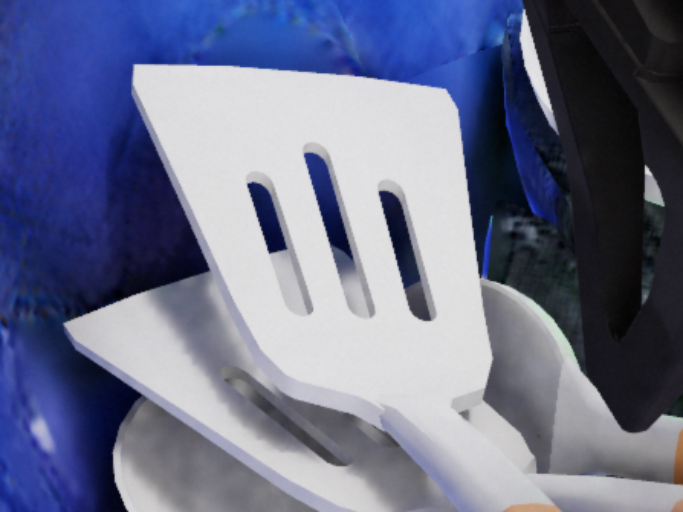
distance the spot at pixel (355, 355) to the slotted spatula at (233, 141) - 54 millimeters
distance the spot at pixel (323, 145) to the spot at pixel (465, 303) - 44 millimeters
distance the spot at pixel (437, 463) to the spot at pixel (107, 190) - 113 millimeters
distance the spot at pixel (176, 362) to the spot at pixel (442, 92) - 87 millimeters
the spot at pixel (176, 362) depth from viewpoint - 662 millimeters
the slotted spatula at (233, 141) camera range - 670 millimeters
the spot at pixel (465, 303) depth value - 667 millimeters
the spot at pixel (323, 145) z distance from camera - 679 millimeters
